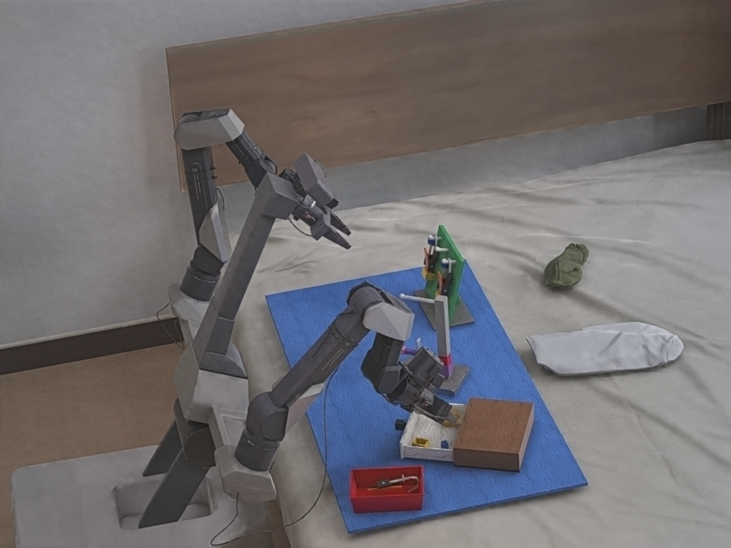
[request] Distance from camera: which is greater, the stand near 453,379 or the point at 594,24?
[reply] The point at 594,24.
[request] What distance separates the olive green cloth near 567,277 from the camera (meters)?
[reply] Roughly 4.53 meters.
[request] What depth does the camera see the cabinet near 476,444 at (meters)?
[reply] Roughly 3.95 meters.
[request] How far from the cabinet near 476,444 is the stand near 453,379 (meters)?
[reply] Roughly 0.30 meters.
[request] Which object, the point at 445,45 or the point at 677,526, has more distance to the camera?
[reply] The point at 445,45.
